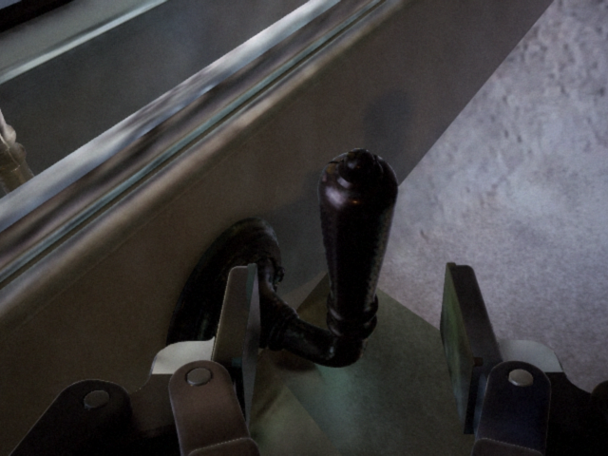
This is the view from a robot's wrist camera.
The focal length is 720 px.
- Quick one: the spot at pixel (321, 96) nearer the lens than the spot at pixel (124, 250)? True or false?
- false
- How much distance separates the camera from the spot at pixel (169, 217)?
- 0.222 meters
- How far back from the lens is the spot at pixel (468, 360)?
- 0.150 meters
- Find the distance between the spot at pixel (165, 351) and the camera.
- 0.154 meters
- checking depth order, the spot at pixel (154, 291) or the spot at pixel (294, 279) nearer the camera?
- the spot at pixel (154, 291)
